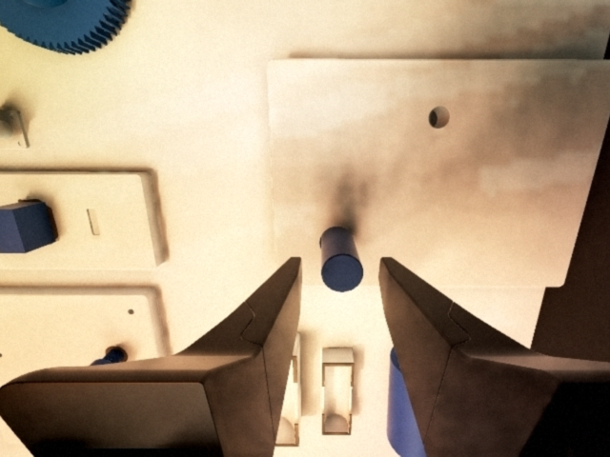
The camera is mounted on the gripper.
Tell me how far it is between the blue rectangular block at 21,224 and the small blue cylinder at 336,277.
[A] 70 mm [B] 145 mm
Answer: [B]
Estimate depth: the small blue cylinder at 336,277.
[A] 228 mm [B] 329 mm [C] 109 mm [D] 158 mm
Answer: [C]
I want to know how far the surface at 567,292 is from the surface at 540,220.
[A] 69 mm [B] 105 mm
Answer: [A]
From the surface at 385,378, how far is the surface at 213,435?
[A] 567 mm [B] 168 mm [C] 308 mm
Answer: [B]
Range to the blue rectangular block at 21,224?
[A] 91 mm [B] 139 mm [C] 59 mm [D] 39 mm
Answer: [B]
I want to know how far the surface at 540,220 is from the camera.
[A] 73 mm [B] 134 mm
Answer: [B]
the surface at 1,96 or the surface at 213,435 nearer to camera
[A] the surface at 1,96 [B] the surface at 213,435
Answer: [B]
